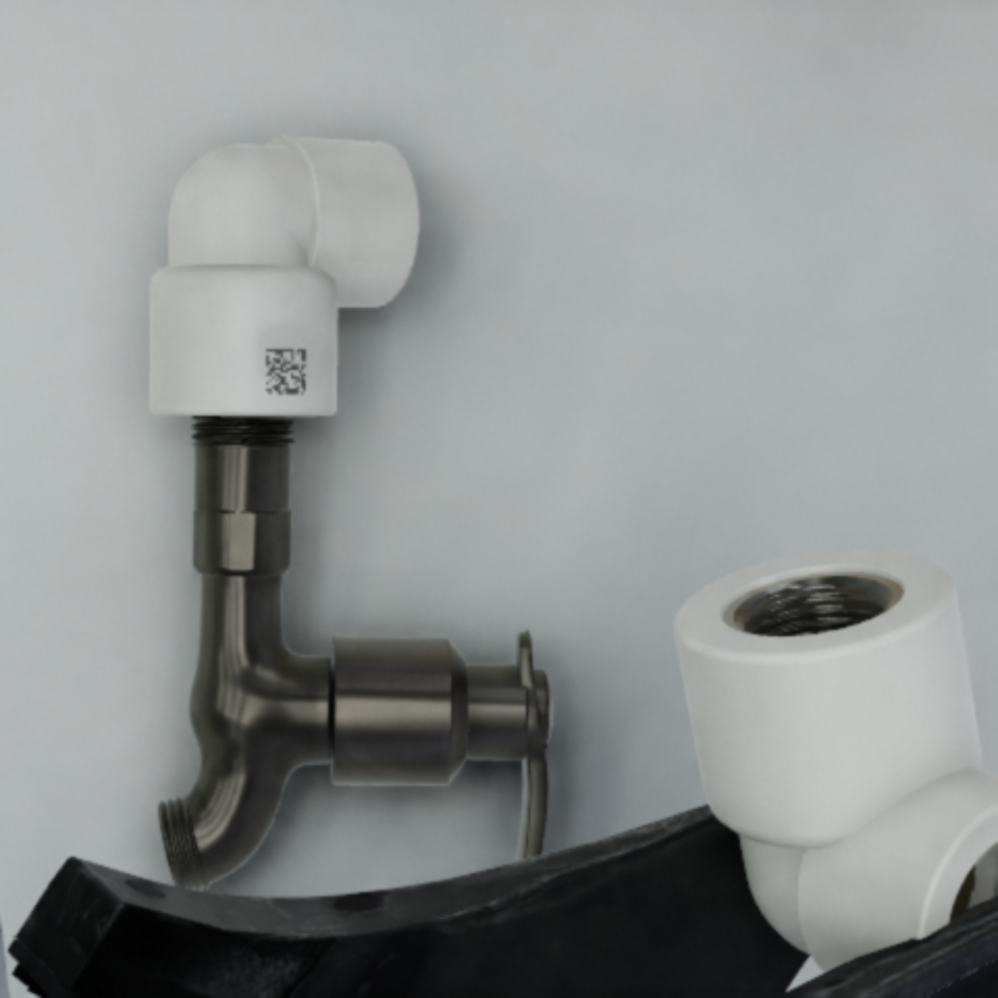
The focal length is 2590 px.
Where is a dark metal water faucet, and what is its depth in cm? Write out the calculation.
Position in the image: (252, 701)
Opposite edges: (197, 650), (544, 671)
Span in pixels = √((544 - 197)² + (671 - 650)²) = 348 px
True span ≈ 6.8 cm
Depth = focal length · true span / span in pixels = 2590 · 6.8 / 348 = 50.6 cm
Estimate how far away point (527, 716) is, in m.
0.508
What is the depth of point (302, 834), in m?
0.531
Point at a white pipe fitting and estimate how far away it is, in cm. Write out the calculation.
Position in the image: (830, 813)
Opposite edges: (702, 787), (977, 727)
Span in pixels = √((977 - 702)² + (787 - 727)²) = 281 px
True span ≈ 3.6 cm
Depth = focal length · true span / span in pixels = 2590 · 3.6 / 281 = 33.2 cm
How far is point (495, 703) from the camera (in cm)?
50.8
